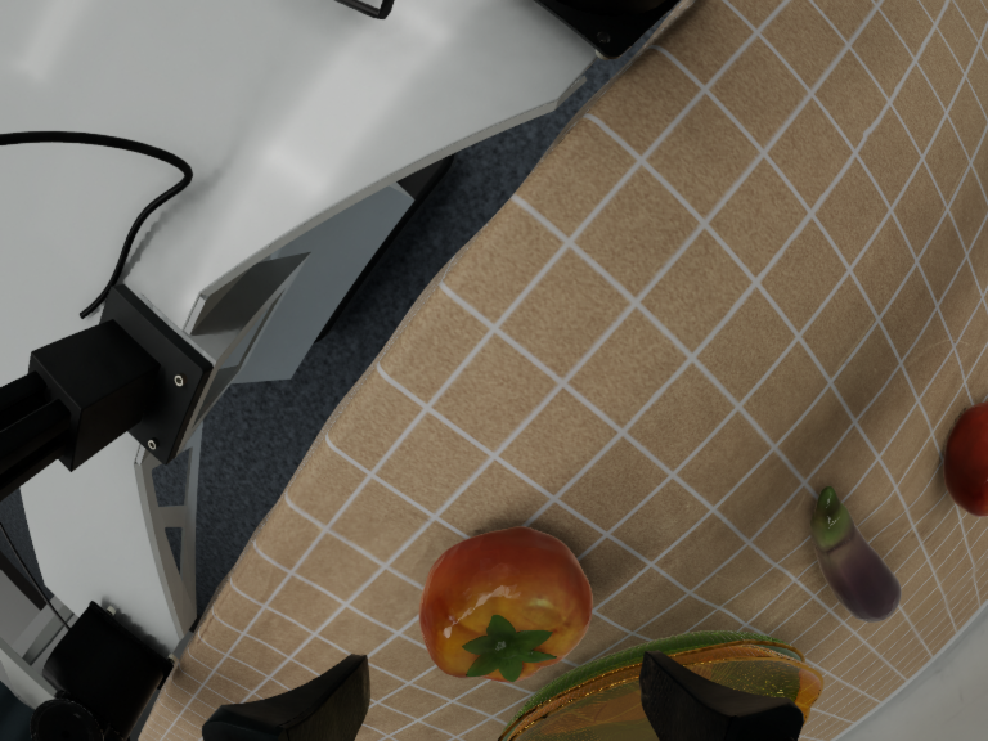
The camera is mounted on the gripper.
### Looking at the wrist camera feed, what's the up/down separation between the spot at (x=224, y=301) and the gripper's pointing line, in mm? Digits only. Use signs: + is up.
+158

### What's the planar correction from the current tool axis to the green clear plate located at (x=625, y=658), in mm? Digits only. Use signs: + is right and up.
+76, -54

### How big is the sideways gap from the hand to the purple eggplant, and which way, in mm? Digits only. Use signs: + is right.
+231

